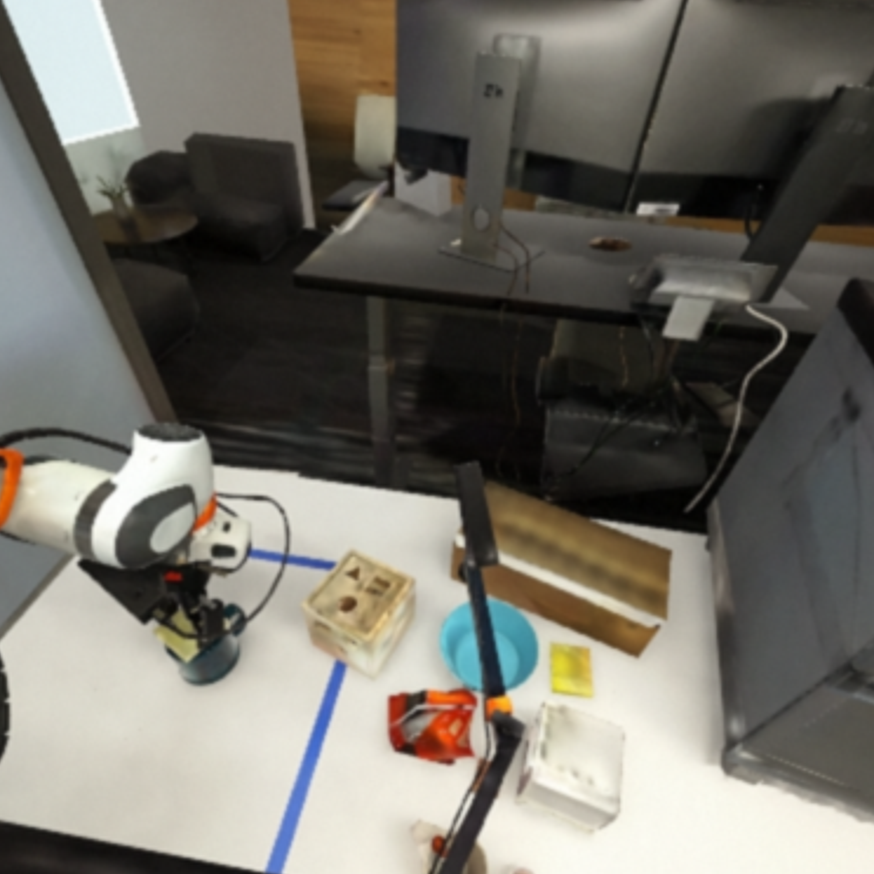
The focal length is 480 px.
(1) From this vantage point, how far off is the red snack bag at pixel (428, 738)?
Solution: About 29.4 inches
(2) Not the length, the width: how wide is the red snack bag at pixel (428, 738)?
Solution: About 5.2 inches
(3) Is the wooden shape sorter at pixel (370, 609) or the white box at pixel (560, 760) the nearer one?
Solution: The white box
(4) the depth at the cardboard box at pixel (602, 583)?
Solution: About 34.6 inches
